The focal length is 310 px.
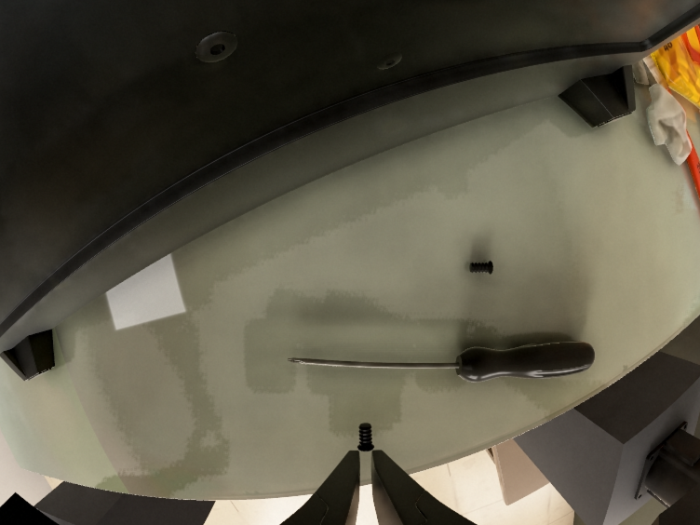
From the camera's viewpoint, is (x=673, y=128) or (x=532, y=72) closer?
(x=532, y=72)

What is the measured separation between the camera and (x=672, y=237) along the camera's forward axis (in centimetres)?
13.4

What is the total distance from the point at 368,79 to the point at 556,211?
12.0cm

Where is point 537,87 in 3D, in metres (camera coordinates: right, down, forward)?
(0.083, -0.077, 0.105)

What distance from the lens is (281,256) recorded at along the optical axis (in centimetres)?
13.4

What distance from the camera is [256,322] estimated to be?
0.444 feet

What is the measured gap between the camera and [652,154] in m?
0.13

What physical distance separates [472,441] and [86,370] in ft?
0.76

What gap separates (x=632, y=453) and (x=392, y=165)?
288mm

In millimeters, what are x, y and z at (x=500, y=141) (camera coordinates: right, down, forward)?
(73, -59, 132)

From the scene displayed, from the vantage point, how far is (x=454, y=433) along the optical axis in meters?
0.14

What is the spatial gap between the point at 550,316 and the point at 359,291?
0.10 metres

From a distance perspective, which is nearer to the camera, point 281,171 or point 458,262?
point 281,171

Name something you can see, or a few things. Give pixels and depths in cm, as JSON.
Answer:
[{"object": "small crumpled white wipe", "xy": [663, 113], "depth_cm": 11.2}, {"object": "black handled screwdriver", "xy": [528, 360], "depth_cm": 12.0}]

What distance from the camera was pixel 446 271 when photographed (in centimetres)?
13.5

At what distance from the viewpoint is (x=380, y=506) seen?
7.8 centimetres

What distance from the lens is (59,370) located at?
0.14m
